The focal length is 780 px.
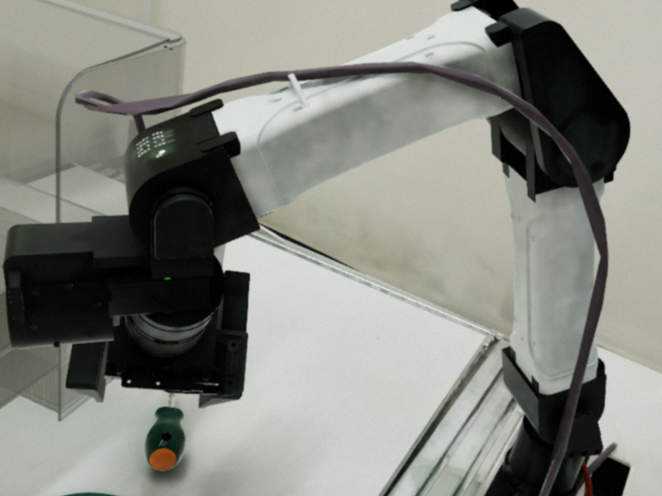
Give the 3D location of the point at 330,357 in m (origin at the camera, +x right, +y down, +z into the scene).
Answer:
(0.000, 0.122, 0.878)

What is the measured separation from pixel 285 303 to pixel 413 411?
8.89 inches

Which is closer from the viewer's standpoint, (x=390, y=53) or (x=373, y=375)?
(x=390, y=53)

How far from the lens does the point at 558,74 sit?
450mm

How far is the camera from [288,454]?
2.423 ft

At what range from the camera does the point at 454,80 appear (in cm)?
44.5

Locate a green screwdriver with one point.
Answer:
[160, 446]

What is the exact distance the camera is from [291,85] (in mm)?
477

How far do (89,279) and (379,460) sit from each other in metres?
0.383

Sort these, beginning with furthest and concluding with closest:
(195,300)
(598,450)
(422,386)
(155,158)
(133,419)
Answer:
1. (422,386)
2. (133,419)
3. (598,450)
4. (195,300)
5. (155,158)

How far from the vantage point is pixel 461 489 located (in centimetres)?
76.5

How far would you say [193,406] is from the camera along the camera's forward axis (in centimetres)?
77.9

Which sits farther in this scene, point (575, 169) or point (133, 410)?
point (133, 410)

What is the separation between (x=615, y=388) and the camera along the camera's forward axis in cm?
90.0

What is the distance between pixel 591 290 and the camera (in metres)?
0.582

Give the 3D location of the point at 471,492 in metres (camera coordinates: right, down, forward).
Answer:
(0.136, 0.237, 0.750)

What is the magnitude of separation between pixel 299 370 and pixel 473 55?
1.589ft

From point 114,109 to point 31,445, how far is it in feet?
1.180
